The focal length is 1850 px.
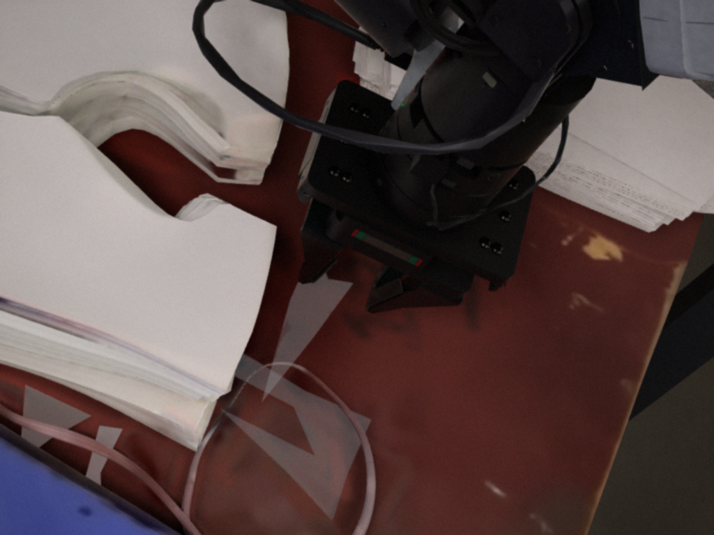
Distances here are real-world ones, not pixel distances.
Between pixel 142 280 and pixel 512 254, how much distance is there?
0.163 m

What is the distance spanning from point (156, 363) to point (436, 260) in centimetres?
13.4

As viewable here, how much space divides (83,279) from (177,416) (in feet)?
0.267

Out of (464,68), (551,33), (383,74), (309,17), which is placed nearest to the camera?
(551,33)

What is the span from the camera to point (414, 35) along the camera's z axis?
0.752 m

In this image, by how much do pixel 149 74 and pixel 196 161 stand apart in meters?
0.066

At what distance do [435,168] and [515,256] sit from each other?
0.076 metres

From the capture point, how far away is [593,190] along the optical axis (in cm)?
98.3

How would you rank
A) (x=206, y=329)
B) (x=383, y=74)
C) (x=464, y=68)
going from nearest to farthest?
(x=464, y=68)
(x=206, y=329)
(x=383, y=74)

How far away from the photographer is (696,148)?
3.265ft

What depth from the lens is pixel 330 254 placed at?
0.833 metres

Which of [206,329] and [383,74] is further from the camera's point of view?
[383,74]

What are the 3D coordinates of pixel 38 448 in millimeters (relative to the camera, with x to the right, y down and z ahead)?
(-133, 76, 774)

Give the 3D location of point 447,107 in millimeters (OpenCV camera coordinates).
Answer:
(37, -65, 750)

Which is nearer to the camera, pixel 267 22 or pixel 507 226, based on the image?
pixel 507 226

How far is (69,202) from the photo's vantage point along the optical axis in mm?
803

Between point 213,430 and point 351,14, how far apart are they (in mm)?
205

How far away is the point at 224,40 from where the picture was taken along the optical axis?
34.72 inches

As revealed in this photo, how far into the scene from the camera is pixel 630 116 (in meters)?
0.985

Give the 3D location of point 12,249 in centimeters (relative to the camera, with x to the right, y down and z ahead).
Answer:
(-14.5, -0.8, 78.1)

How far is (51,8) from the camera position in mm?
848

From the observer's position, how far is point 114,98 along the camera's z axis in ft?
2.883

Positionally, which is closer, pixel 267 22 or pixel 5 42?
pixel 5 42
